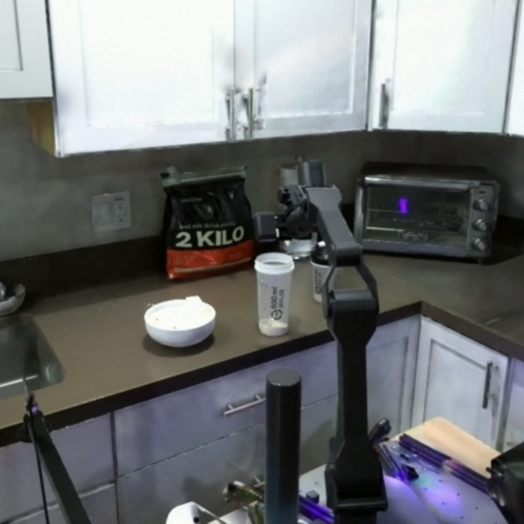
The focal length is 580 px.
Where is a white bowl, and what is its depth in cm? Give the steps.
Position in the image: (171, 336)
Edge pixels: (145, 323), (214, 323)
Size in pixels = 214 - 145 = 69 px
Actual size ≈ 15.7 cm
Distance = focal length · actual size / size in pixels = 580 · 15.7 / 69 = 132.0 cm
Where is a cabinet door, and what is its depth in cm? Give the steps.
Position in the image: (123, 53)
Edge pixels: (50, 27), (233, 25)
Size in pixels = √((233 - 50)² + (27 - 25)²) = 183 px
Actual size ≈ 45.0 cm
Distance = focal length · actual size / size in pixels = 580 · 45.0 / 183 = 142.6 cm
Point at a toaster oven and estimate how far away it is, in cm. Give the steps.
Position in the image: (409, 214)
Edge pixels: (355, 204), (497, 217)
Size in pixels = √((497 - 355)² + (217 - 204)²) = 143 px
Actual size ≈ 44.2 cm
Distance = focal length · actual size / size in pixels = 580 · 44.2 / 143 = 179.3 cm
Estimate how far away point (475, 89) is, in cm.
167.5
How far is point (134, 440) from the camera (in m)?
1.225
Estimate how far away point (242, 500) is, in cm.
104.3
